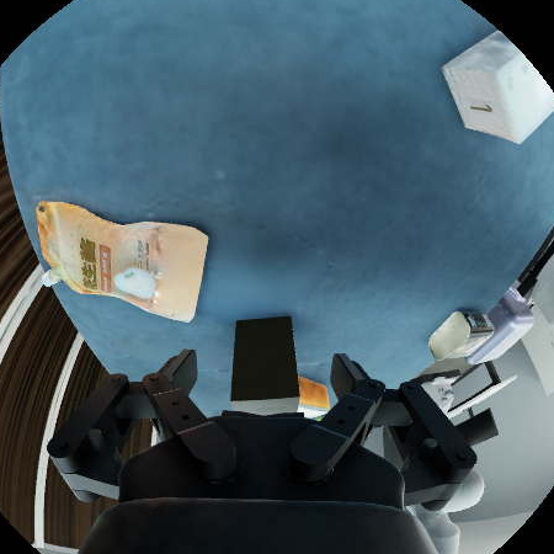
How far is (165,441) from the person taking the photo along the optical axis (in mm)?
57

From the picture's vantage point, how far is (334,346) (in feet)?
1.104

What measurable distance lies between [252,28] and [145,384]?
0.661 ft

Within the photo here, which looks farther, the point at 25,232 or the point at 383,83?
the point at 25,232

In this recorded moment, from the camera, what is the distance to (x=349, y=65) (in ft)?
0.355

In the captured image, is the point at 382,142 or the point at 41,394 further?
the point at 41,394

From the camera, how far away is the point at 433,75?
0.105 metres

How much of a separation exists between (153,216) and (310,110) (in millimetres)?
142

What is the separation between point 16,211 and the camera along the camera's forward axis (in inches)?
14.80

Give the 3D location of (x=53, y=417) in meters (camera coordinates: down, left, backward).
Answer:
(0.593, 0.958, -0.571)

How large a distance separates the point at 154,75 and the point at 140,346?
0.330m

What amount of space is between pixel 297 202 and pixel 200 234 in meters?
0.080

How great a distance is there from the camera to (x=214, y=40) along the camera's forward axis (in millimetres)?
91

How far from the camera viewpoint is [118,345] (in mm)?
298

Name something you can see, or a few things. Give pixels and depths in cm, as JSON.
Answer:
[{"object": "orange spout pouch", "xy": [85, 265], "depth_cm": 16.5}, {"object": "black food can", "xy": [451, 333], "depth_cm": 31.5}]

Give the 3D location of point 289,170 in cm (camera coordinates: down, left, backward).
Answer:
(-7.6, -1.0, -16.1)

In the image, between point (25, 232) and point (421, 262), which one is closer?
point (421, 262)

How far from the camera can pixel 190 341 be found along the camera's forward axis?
0.977ft
